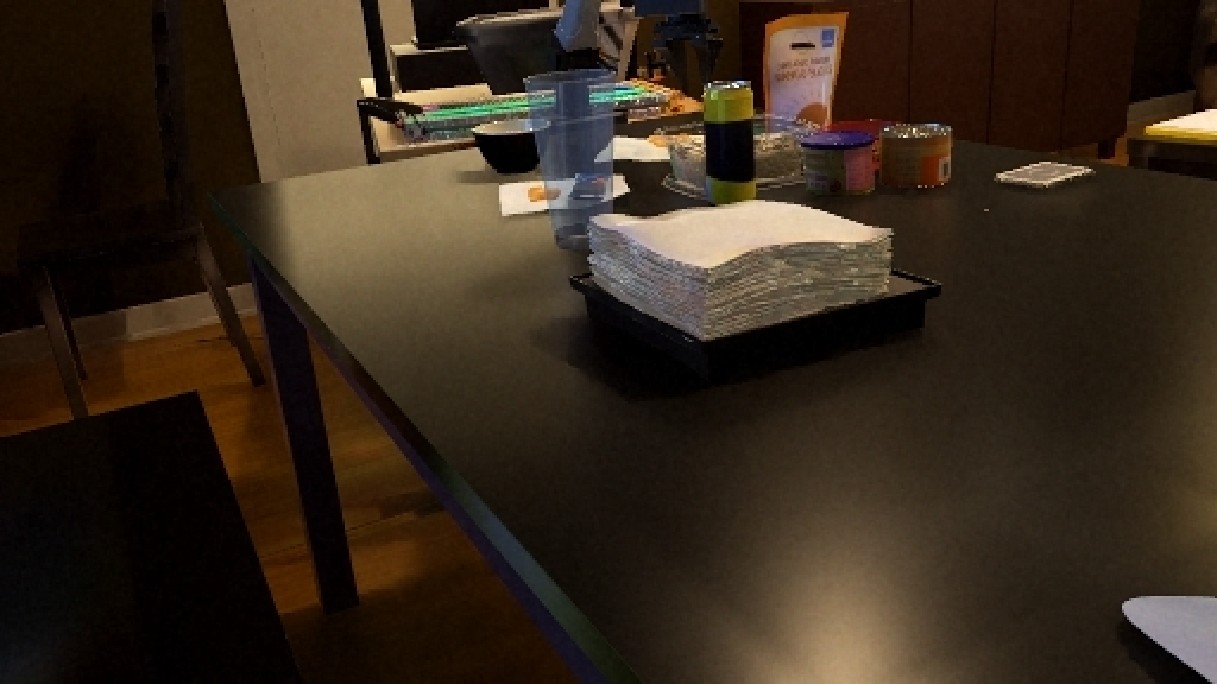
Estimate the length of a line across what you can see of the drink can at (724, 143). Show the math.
Real size ~ 5.6 cm
Edges: (703, 143), (753, 143)
Size in pixels = 753 - 703 = 50 px
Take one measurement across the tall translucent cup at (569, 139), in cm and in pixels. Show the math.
Real size ~ 19.1 cm
Edges: (569, 71), (569, 249)
Size in pixels = 249 - 71 = 178 px
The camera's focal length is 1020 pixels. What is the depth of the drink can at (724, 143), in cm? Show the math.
Distance = focal length * real size / size in pixels = 1020 * 5.6 / 50 = 114.2 cm
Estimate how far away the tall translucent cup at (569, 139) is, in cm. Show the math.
Distance = focal length * real size / size in pixels = 1020 * 19.1 / 178 = 109.4 cm
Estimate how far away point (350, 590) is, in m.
1.757
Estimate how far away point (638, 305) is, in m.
0.788
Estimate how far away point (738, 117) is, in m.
1.125
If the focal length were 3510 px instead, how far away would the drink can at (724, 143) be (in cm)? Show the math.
Distance = focal length * real size / size in pixels = 3510 * 5.6 / 50 = 393.1 cm
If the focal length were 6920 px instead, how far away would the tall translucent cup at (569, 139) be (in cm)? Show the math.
Distance = focal length * real size / size in pixels = 6920 * 19.1 / 178 = 742.5 cm
